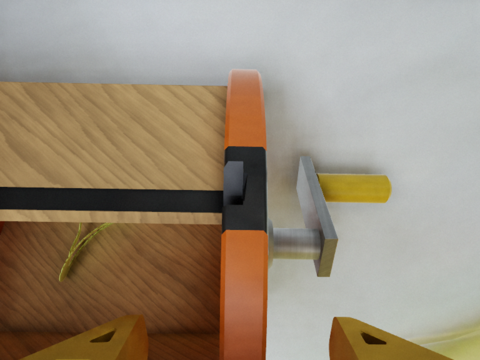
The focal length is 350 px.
Question: Could you work out how far sideways the hand needs to shift to line up with the yellow hair clip? Tell me briefly.
Answer: 87 millimeters to the left, roughly.

Question: Up or down in my own frame, to aim at the surface at [206, 82]? Answer in a sentence.
Answer: Head up to aim at the surface at [206, 82].

Question: In this picture, the surface at [206, 82] is left of the gripper or right? Tell me briefly.
Answer: Left for the surface at [206, 82].

Question: What's the distance from the claw tips to the surface at [39, 296]? Answer in a sentence.
Answer: The fingertips are 128 millimeters from the surface at [39, 296].

Question: I need to center on the surface at [62, 297]. Shift left or right? Answer in a sentence.
Answer: Pretty sure it's left.

Question: What distance along the pointing axis separates the jaws from the yellow hair clip? Tell me briefly.
Answer: Estimated 68 millimeters.

Question: If the end effector travels 100 millimeters straight along where it's pointed, does it stop short of the surface at [62, 297]? Write 1 for yes and 0 for no.
Answer: 0

